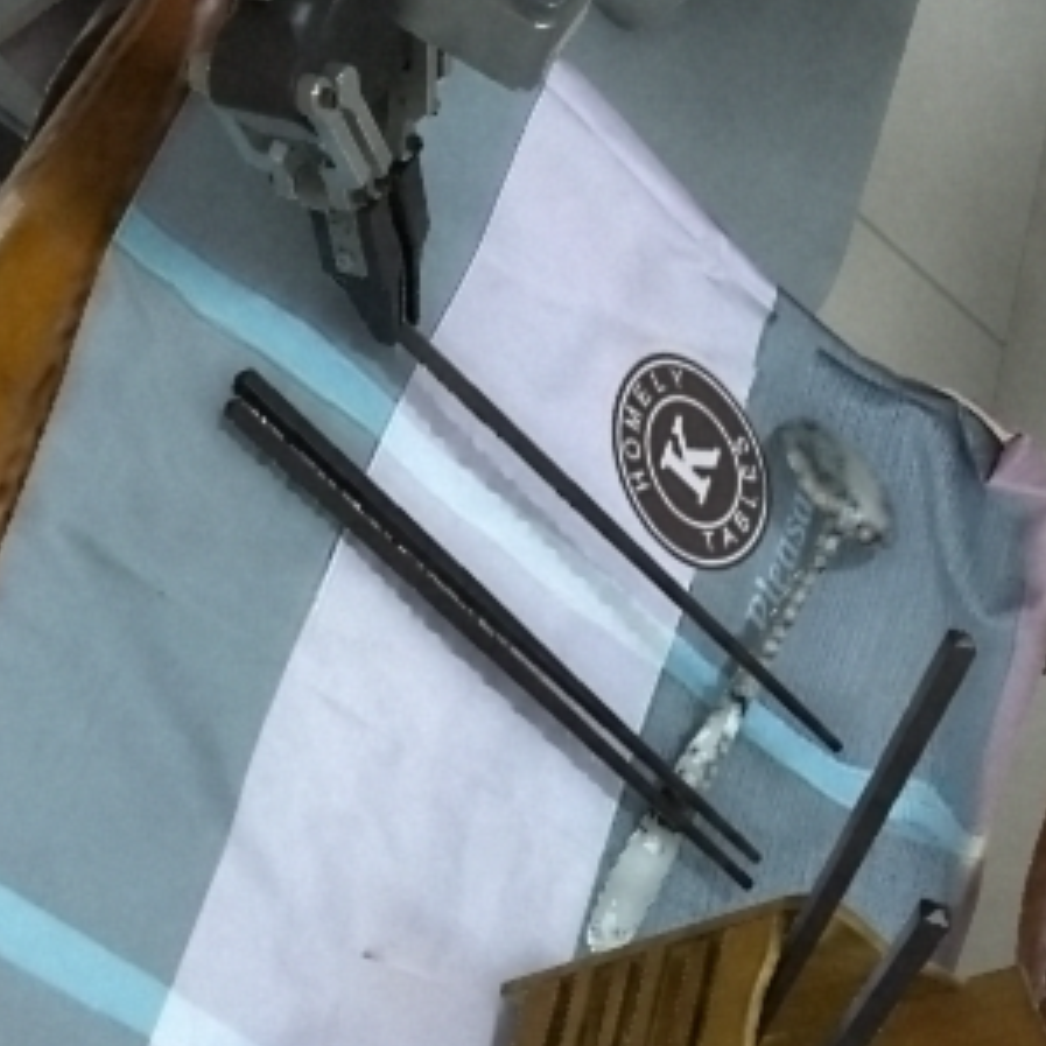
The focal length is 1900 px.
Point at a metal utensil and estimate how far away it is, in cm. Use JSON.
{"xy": [816, 470], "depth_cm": 72.1}
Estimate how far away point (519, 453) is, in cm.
62.0
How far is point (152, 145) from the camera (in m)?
0.579
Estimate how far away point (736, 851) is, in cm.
69.0
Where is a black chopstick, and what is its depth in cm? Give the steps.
Position in the image: (701, 613)
Endpoints: (402, 331), (837, 751)
Apparent span = √((837 − 402)² + (751 − 331)²) = 605 px
Physical span ≈ 21.1 cm
Distance from the camera = focal length × physical span / apparent span = 1900 × 21.1 / 605 = 66.3 cm
